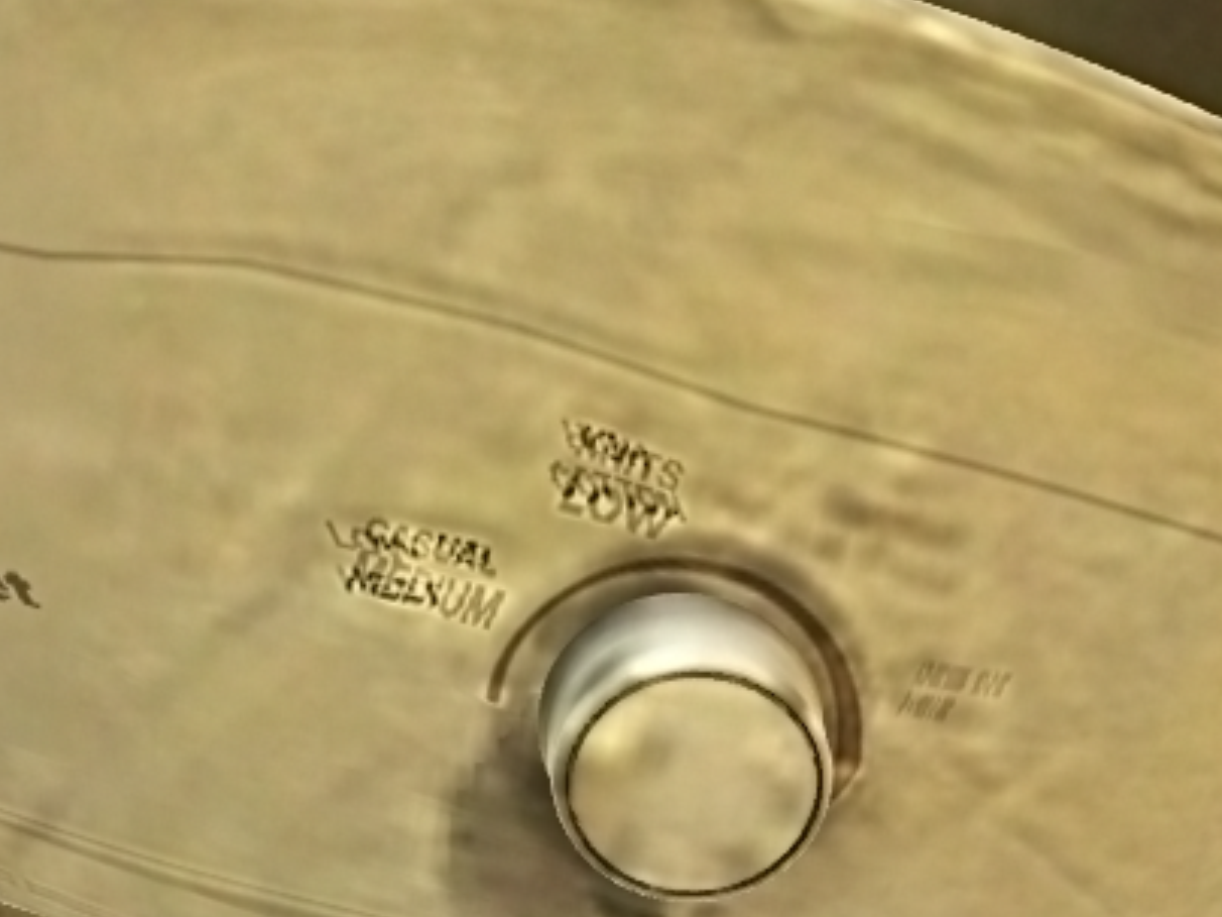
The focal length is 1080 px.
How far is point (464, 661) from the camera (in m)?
0.142
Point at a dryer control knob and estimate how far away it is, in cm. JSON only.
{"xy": [733, 739], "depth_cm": 12.5}
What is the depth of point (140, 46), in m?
0.119
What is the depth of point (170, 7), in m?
0.118
